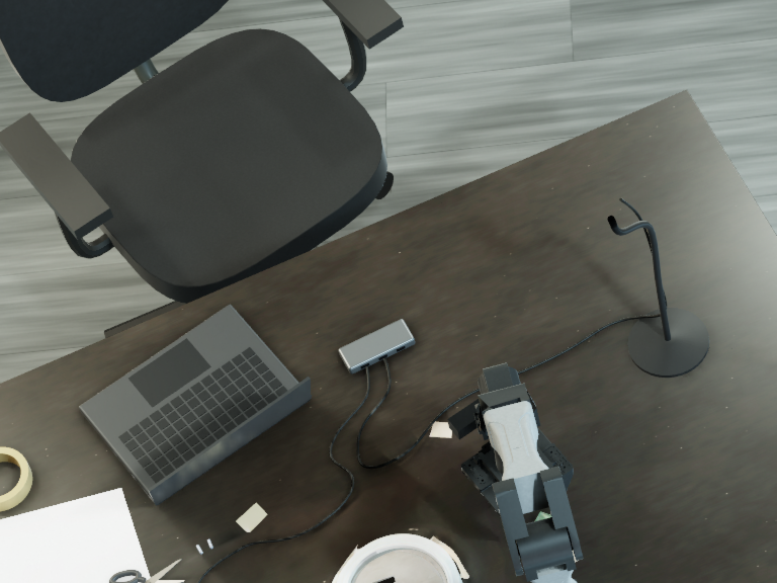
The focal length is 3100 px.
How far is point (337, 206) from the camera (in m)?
5.175
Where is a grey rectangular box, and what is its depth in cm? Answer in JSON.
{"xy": [394, 342], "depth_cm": 466.1}
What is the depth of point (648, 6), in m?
5.900
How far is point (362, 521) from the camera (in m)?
4.516
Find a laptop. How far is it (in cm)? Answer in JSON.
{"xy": [175, 416], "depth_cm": 466.5}
